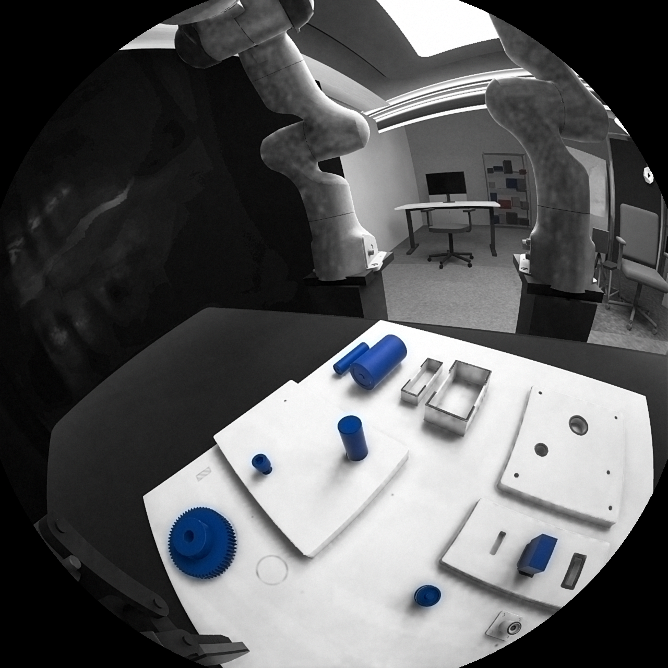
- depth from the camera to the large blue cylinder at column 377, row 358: 9.3 inches
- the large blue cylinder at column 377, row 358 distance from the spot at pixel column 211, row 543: 8.5 inches
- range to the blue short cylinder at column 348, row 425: 6.0 inches
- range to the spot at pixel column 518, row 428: 6.1 inches
